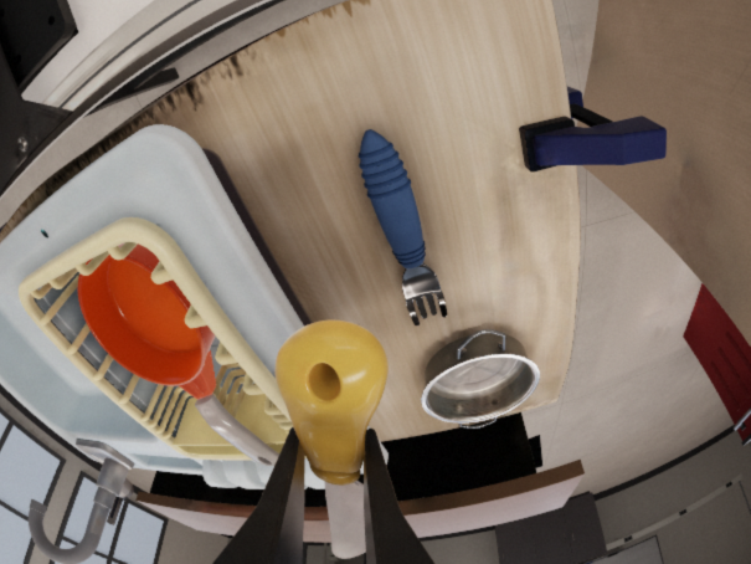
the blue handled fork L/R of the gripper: right
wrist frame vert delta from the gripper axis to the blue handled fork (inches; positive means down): -1
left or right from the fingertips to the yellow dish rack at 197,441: left
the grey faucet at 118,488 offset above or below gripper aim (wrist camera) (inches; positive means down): 9
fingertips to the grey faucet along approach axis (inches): 3
